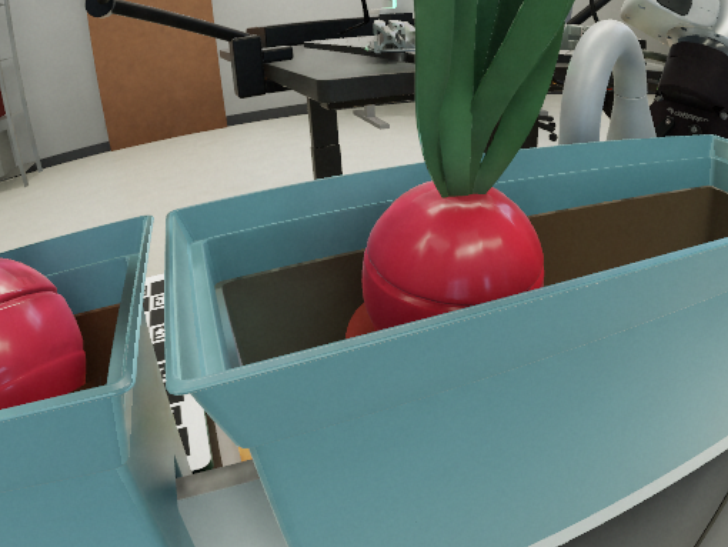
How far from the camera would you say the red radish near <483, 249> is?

Around 4.6 inches.

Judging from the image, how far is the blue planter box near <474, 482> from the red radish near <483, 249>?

Around 2.4 inches.

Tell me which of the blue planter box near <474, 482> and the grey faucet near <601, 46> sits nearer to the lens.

The blue planter box.

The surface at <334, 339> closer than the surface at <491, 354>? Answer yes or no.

No.

